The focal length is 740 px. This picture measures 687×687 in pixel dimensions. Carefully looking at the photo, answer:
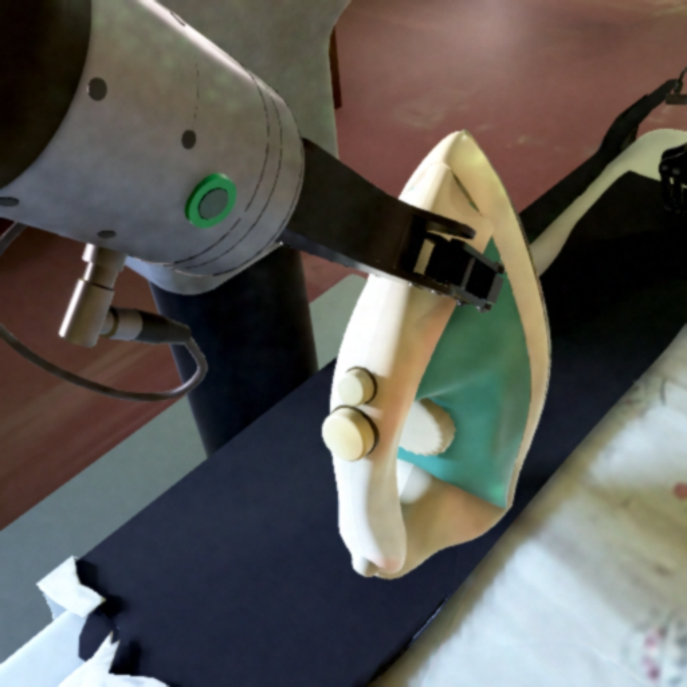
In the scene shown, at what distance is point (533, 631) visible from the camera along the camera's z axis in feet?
1.460

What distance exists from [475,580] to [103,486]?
1.207 meters

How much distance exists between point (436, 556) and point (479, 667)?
0.072m

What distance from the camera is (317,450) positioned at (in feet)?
1.813

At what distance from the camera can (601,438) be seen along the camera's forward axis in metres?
0.547

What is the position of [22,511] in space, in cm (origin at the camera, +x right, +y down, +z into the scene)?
(-65.2, 34.1, 150.5)

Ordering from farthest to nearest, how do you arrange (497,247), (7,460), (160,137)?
(7,460) > (497,247) > (160,137)

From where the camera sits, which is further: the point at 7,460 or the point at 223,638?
the point at 7,460

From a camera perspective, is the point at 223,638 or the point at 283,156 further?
the point at 223,638

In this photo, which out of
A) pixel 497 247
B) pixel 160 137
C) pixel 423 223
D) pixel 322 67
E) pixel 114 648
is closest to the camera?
pixel 160 137

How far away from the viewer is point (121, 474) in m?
1.543

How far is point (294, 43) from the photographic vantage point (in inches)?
18.43

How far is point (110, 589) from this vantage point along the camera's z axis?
0.482m

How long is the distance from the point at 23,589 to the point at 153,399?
130.6 centimetres

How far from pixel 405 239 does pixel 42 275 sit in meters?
2.053

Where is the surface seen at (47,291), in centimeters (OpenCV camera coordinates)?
(-81.7, -14.3, 204.9)

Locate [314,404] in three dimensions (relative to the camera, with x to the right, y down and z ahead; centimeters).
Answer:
(-2.3, 4.8, 58.7)

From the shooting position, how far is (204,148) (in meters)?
0.161

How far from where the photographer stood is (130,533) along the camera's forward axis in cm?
51.3

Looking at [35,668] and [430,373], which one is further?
[35,668]

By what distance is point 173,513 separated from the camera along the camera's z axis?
52.2cm

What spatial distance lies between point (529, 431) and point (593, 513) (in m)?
0.121
